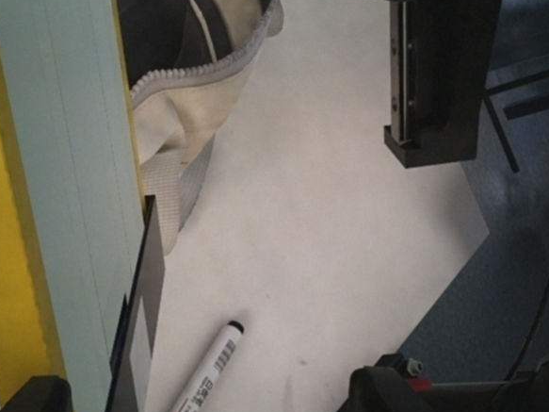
A string stretched from the long black box located at (150, 271) to the white marker located at (199, 381) would measure 0.23 metres.
Looking through the camera, the white marker located at (199, 381) is about 0.46 metres away.
Given the long black box located at (150, 271) and the point at (167, 366), the farther one from the lens is the point at (167, 366).
